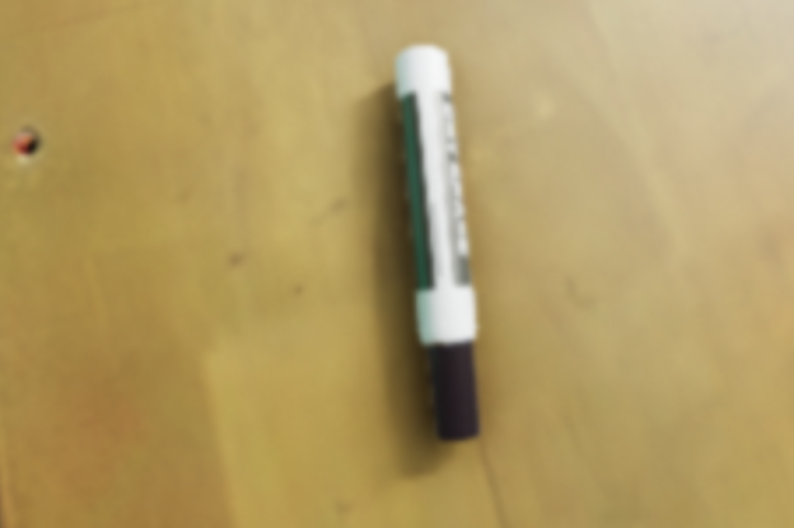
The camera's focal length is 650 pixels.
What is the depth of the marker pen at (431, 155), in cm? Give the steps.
Actual size ≈ 9.2 cm
Opposite edges: (421, 45), (448, 341)
Size in pixels = √((448 - 421)² + (341 - 45)²) = 297 px
Depth = focal length × actual size / size in pixels = 650 × 9.2 / 297 = 20.1 cm
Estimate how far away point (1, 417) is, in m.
0.20
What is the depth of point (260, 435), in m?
0.20
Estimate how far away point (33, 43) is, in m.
0.22
